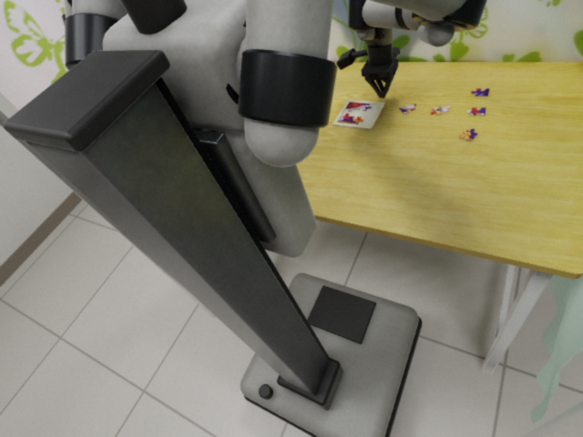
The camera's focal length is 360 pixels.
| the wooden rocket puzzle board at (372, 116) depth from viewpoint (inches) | 37.2 |
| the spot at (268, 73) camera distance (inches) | 12.6 |
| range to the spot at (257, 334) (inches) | 24.7 |
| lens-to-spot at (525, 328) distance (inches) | 47.7 |
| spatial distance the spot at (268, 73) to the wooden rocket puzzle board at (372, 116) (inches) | 26.9 |
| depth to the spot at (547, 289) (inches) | 49.9 |
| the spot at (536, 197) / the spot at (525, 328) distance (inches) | 29.7 |
